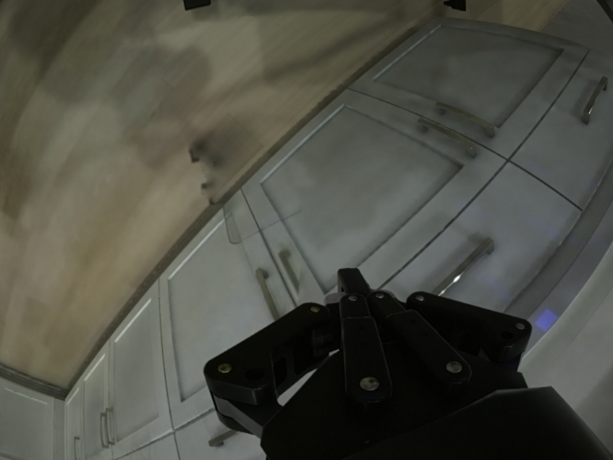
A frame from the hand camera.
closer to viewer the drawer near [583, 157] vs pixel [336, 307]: pixel [336, 307]
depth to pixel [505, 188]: 39.6 cm
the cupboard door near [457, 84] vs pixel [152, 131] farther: pixel [152, 131]
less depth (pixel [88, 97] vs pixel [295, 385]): pixel [295, 385]
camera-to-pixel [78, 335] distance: 107.0 cm
